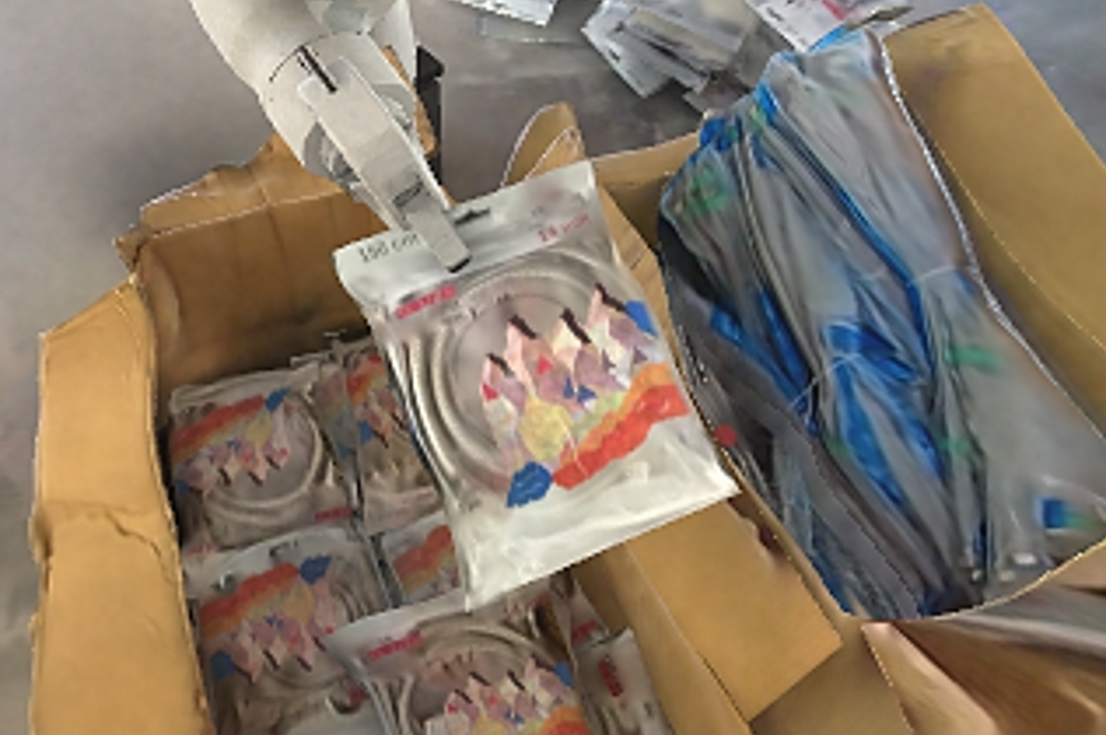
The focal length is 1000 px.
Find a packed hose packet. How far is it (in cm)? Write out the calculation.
Pixel: (218, 470)
Endpoints: (175, 495), (331, 461)
Apparent span = √((331 − 175)² + (495 − 461)²) = 160 px
True span ≈ 15.2 cm
Depth = focal length × true span ÷ apparent span = 1000 × 15.2 ÷ 160 = 95.0 cm
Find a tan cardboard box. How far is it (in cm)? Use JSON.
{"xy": [992, 684], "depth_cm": 77.2}
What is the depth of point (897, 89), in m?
1.091
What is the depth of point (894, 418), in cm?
103.0
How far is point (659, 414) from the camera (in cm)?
60.2
